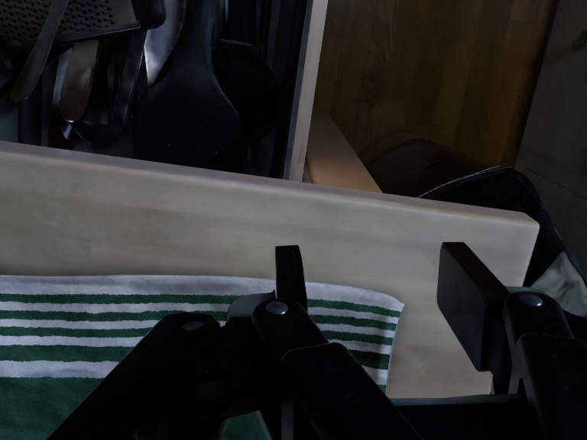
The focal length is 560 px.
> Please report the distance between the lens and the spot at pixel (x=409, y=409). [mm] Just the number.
95
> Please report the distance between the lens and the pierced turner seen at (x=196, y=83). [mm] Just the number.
421
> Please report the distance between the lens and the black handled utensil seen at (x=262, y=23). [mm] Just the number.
458
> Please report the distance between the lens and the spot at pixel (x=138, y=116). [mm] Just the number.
435
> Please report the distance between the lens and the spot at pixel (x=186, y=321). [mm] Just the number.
117
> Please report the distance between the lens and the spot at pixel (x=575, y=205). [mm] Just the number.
1006
